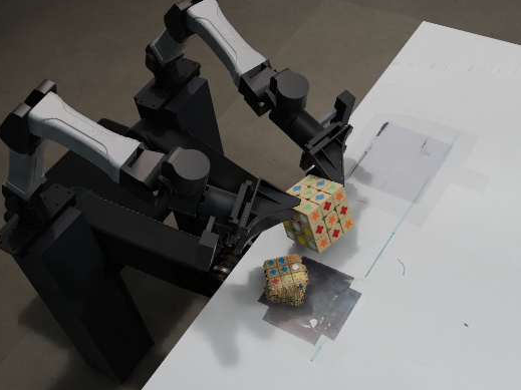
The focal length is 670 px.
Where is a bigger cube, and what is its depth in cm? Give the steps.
Location: (317, 215)
Endpoints: (294, 185), (337, 239)
Size in the image = √((337 - 294)² + (239 - 185)²) = 69 px
True size ≈ 12.4 cm
Distance from the camera = focal length × true size / size in the image = 670 × 12.4 / 69 = 120.4 cm
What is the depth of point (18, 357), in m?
2.056
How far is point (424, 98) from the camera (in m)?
1.454
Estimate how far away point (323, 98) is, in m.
2.616
